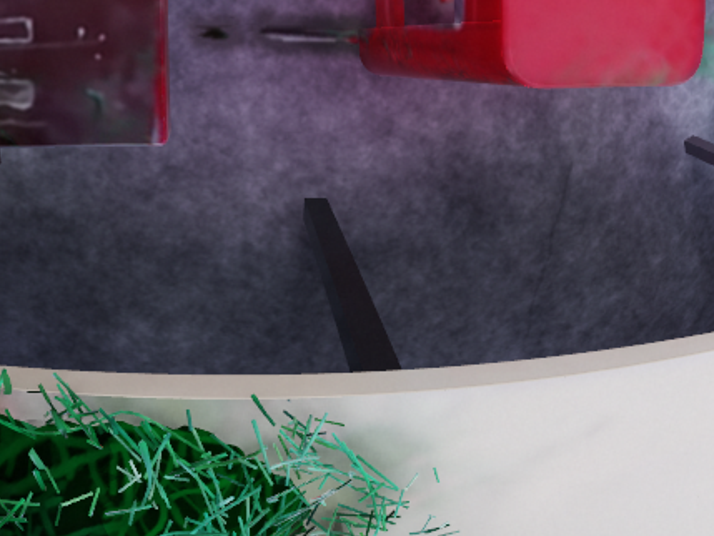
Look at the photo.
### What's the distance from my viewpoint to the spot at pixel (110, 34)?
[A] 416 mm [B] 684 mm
A

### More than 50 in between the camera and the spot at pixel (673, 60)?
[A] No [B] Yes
A

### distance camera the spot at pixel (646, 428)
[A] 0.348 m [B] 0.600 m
A

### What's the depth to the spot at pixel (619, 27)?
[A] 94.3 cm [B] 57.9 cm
B

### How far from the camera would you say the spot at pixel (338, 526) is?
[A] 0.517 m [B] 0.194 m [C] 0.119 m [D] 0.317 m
D

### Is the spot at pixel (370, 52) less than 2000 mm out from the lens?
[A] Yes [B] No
A

